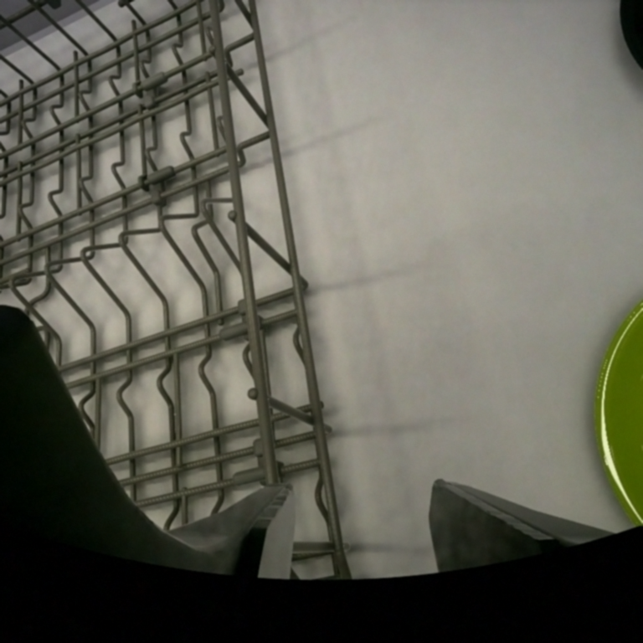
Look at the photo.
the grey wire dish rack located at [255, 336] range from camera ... 24.3 centimetres
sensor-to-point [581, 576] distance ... 1.6 centimetres
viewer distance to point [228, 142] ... 28.2 centimetres
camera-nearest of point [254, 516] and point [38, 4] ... Point [254, 516]
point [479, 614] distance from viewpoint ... 1.8 centimetres
